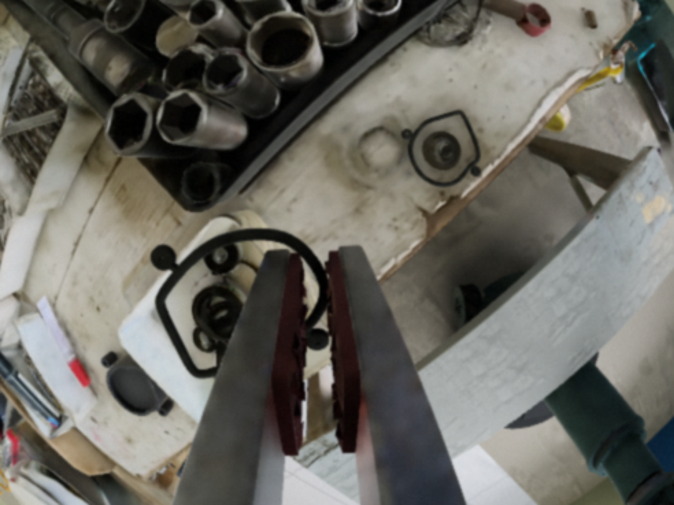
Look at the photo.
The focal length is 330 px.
Query: Going by the picture from the wrist, should the gripper shift up or shift down to point at the dark socket located at x=137, y=23?
Result: Up
Query: The white bin located at x=13, y=267: how far in front of the fingers, along the direction the hand points? Use m. Round it.
Result: 0.12 m
Query: Looking down from my wrist, is the white bin located at x=13, y=267 off to my left?
Result: Yes
Query: By how much, and which way, is the dark socket located at x=137, y=23 off to the side of the gripper? Use m. Round it.
Result: 0.09 m left
Query: How far forward, along the gripper's axis, is the dark socket located at x=137, y=23 from the tips of the jaws? Use m. Round it.
Result: 0.10 m
